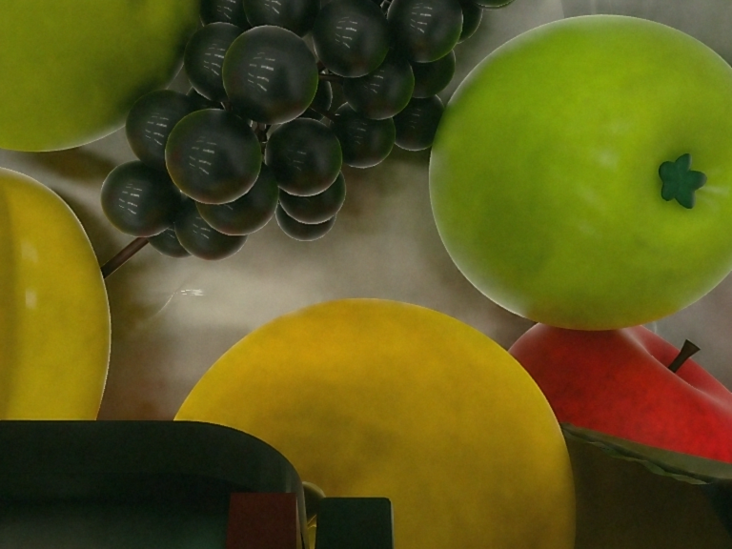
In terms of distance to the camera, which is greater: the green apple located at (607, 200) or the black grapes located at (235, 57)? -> green apple
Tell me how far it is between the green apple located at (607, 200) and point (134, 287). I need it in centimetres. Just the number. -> 13
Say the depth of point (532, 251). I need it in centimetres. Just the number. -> 15
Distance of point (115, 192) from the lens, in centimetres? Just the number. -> 14
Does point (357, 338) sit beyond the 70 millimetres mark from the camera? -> yes
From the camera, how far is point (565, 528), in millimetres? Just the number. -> 110
